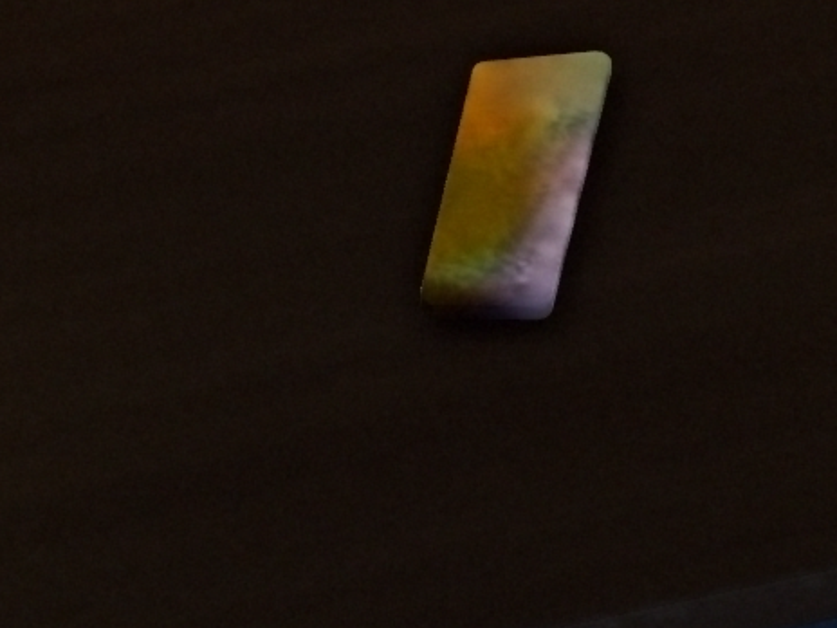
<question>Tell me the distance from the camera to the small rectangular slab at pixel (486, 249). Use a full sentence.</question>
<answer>From the lens, the small rectangular slab at pixel (486, 249) is about 49.4 centimetres away.</answer>
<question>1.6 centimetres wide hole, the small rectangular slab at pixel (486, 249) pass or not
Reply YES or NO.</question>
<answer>NO.</answer>
